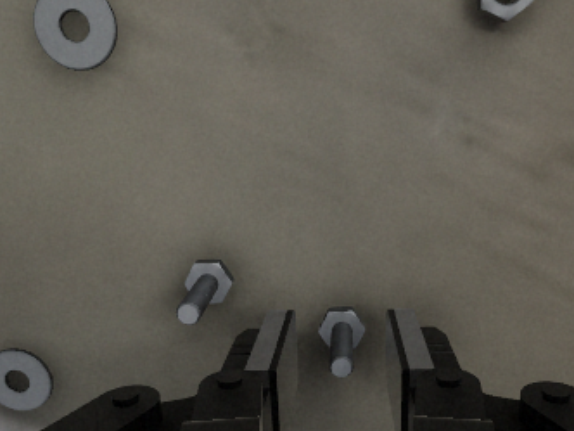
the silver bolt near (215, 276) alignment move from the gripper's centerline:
Left 35 millimetres; up 16 millimetres.
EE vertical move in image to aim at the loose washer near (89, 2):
Up.
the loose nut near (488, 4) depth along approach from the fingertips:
14 millimetres.
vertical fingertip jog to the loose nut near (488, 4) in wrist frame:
Up 83 millimetres.
